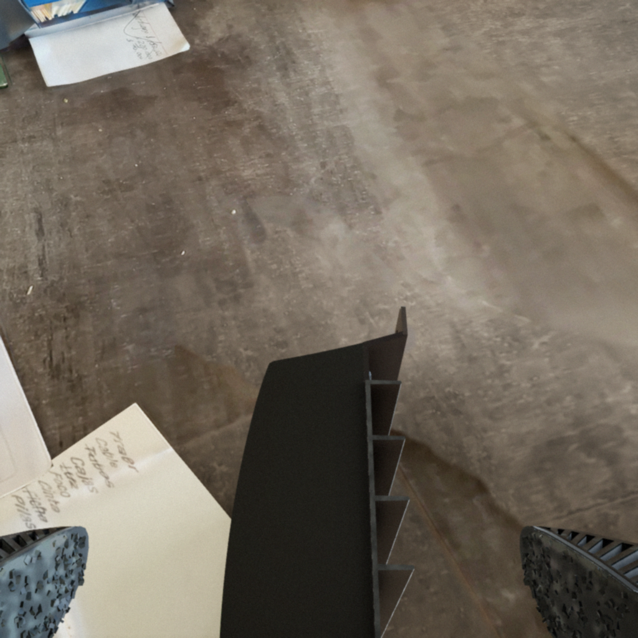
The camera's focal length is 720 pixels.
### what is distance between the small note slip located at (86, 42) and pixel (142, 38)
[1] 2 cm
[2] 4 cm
[2]

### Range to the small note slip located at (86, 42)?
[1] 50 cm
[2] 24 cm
[1]

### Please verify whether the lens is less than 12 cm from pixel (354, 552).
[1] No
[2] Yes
[1]

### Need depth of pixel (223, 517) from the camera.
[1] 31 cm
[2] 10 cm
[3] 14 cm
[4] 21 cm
[1]

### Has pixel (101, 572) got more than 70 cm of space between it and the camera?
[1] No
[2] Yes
[1]

